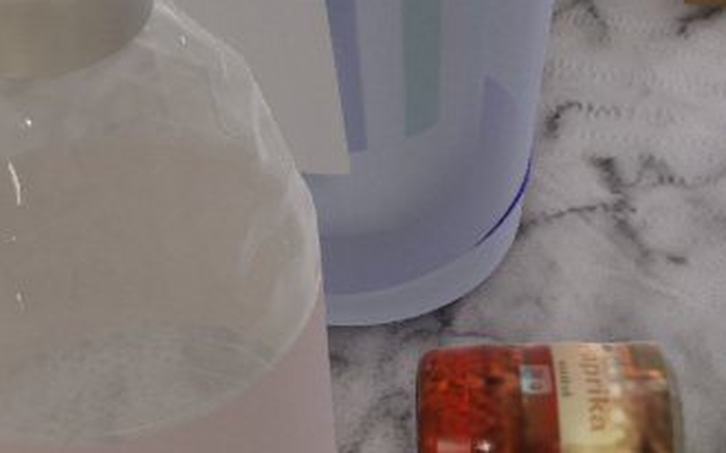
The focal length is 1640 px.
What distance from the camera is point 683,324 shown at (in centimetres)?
41.0

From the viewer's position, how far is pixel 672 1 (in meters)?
0.509

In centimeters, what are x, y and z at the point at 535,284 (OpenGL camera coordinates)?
(4.4, -1.5, -42.3)

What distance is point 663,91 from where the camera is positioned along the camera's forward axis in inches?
18.80

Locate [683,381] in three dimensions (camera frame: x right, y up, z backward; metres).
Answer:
(0.077, -0.037, -0.397)

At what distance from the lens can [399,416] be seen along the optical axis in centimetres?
39.2

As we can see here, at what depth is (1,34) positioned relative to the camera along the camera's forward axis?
189mm

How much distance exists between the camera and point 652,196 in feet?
1.460

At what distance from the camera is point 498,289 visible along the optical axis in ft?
1.384

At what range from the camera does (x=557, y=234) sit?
436 millimetres

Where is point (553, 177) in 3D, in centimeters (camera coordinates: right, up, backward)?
(5.2, 1.3, -45.3)

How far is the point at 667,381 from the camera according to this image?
338 millimetres
